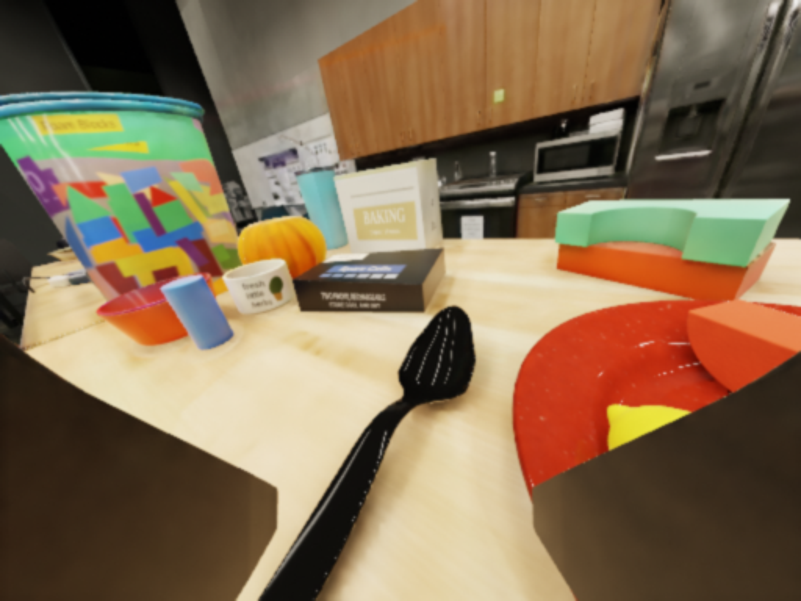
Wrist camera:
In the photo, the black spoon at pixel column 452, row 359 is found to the right of the gripper.
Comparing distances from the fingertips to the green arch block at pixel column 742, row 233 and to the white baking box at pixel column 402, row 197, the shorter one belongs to the green arch block.
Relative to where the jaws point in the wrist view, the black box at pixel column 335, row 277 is 9.5 cm up.
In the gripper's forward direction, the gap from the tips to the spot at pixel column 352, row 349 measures 17.5 cm.
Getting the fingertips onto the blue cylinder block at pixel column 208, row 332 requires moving 21.2 cm to the left, 3.1 cm up and 21.1 cm forward.
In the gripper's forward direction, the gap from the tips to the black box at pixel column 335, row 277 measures 23.6 cm.
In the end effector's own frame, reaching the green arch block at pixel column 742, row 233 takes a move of 25.5 cm to the right, 11.3 cm up and 11.7 cm forward.
